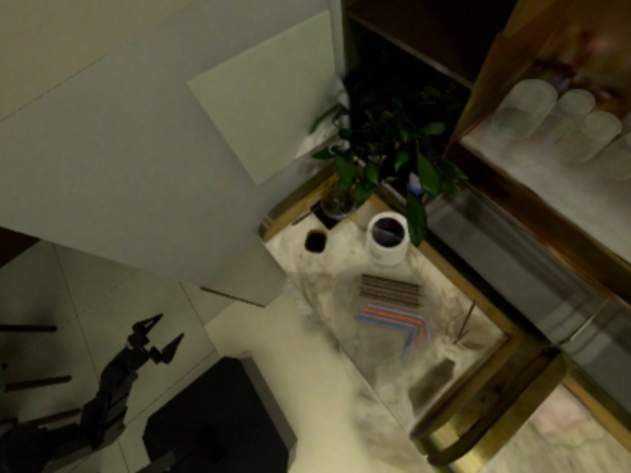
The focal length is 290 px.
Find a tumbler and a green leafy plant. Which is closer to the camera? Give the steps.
Tumbler: pixel (521, 101), depth: about 49.4 cm
Green leafy plant: pixel (391, 134), depth: about 68.2 cm
Comparison: 49.4 < 68.2
Closer: tumbler
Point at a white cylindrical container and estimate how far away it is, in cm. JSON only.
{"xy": [393, 224], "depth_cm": 99.0}
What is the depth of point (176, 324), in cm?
194.7
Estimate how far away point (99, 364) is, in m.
1.92
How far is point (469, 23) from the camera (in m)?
0.51
